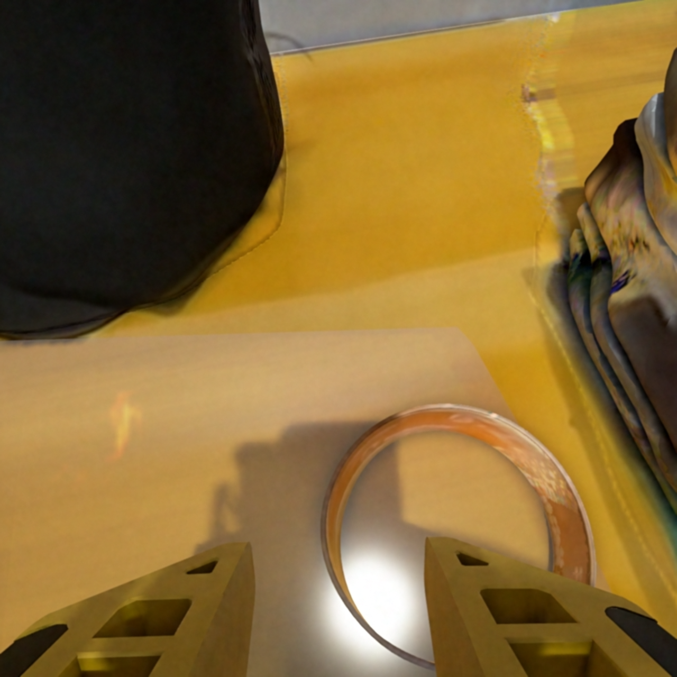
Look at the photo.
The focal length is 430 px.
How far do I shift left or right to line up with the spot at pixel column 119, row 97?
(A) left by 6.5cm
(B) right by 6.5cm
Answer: (A) left by 6.5cm
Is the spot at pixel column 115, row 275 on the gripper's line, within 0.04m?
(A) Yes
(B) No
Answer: (B) No
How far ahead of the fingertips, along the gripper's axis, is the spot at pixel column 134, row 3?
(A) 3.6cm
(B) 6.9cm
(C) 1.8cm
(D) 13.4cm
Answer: (B) 6.9cm
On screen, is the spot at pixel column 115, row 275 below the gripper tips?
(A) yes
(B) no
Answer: (B) no
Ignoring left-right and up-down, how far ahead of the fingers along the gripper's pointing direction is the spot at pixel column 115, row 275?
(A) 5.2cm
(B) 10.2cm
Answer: (B) 10.2cm
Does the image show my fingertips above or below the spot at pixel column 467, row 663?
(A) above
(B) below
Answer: (A) above
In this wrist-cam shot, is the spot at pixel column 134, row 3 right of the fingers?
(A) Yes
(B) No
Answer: (B) No
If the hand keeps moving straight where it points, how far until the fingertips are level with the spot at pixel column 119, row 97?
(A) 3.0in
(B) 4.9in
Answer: (A) 3.0in
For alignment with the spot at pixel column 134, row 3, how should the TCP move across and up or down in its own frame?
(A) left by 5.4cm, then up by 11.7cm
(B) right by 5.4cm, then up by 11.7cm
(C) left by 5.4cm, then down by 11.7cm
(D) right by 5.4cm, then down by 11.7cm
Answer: (A) left by 5.4cm, then up by 11.7cm
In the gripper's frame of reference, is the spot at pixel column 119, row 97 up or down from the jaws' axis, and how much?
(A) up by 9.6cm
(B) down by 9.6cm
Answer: (A) up by 9.6cm
